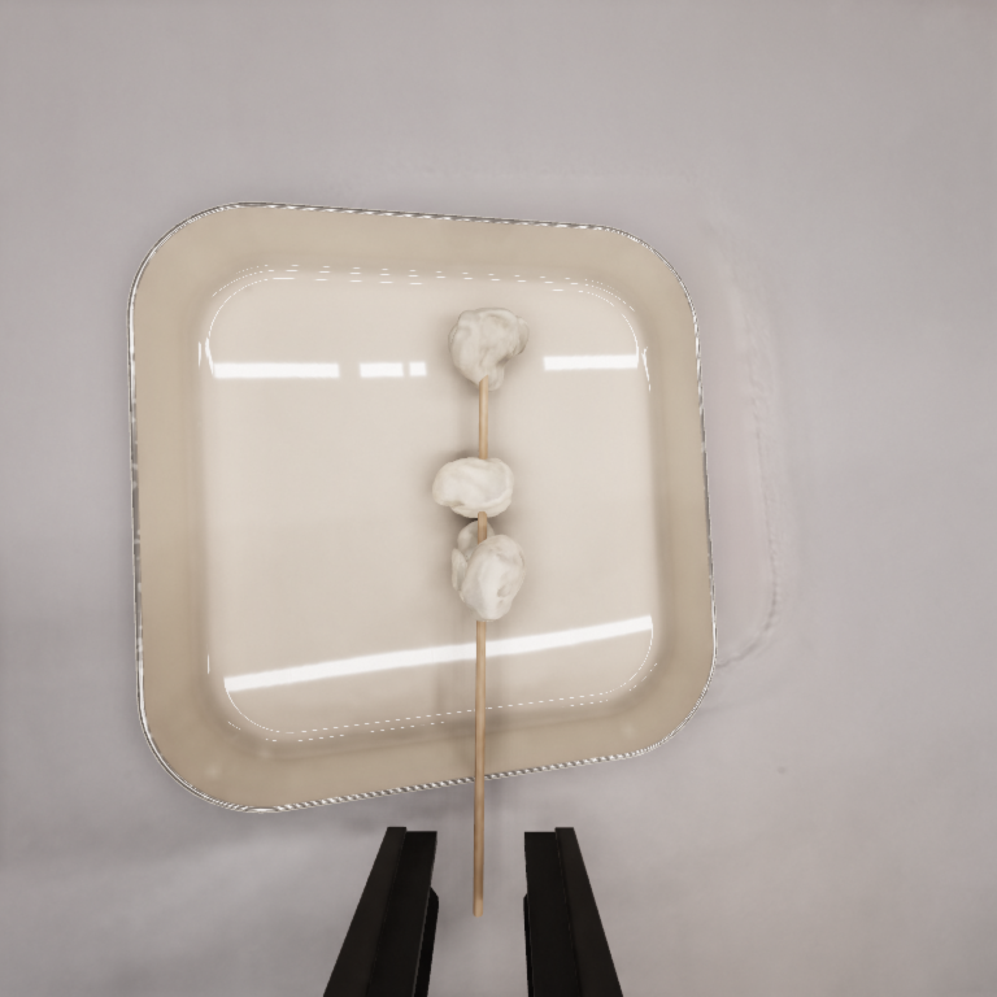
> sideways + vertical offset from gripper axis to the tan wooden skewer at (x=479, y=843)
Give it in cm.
left by 0.0; up by 0.4
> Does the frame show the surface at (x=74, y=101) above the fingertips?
yes
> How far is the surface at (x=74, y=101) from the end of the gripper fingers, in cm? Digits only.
23.0
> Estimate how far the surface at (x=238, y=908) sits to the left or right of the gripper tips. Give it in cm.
left by 6.7
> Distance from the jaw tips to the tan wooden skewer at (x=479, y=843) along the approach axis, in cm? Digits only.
0.5
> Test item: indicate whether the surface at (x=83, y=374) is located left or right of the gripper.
left
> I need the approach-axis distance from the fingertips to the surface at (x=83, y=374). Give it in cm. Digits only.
3.0
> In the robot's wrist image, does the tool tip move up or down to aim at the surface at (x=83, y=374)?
up
